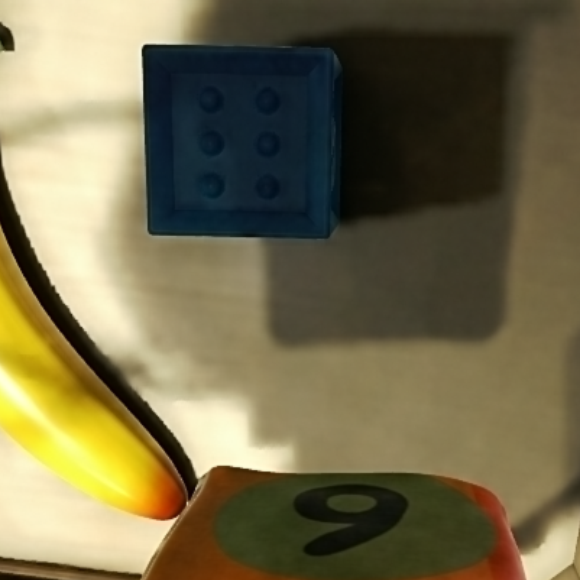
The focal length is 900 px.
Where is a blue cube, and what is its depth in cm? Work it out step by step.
Location: (274, 117)
Edges: (238, 237), (242, 46)
Size in the image = √((242 - 238)² + (237 - 46)²) = 191 px
Physical size ≈ 5.4 cm
Distance = focal length · physical size / size in the image = 900 · 5.4 / 191 = 25.4 cm
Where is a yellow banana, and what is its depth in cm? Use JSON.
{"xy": [52, 411], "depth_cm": 30.0}
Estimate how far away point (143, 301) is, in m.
0.325
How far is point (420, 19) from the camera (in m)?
0.303
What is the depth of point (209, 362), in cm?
32.9
